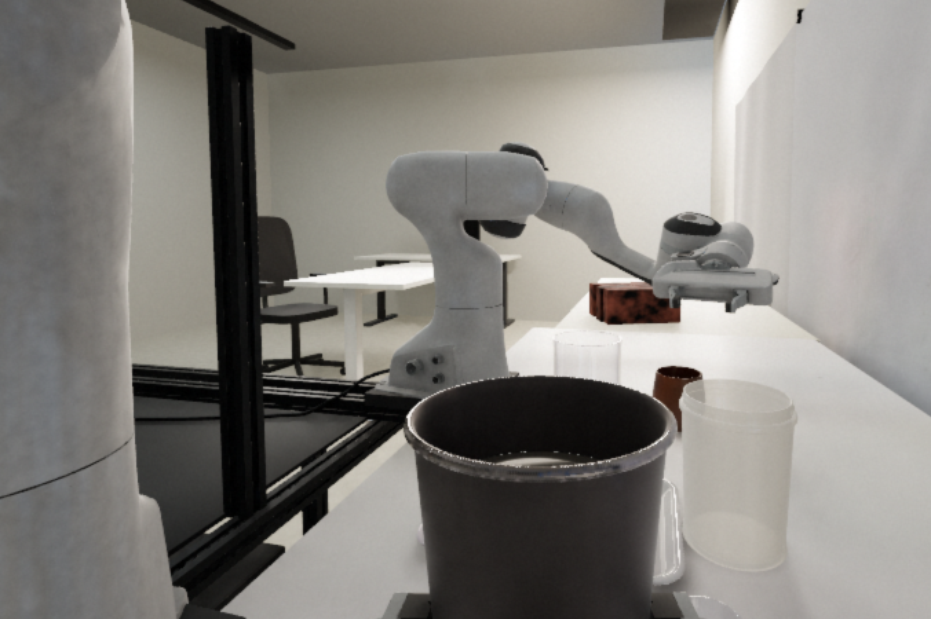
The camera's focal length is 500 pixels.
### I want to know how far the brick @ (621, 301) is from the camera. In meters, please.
Roughly 1.503 meters from the viewpoint.

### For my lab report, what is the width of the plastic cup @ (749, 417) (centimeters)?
Looks like 8.9 centimeters.

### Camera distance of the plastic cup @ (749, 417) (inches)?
Somewhere near 16.4 inches.

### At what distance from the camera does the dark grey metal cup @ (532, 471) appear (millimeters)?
125 millimeters.

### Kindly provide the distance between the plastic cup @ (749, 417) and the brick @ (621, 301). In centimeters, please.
Best guess: 108.9 centimeters.

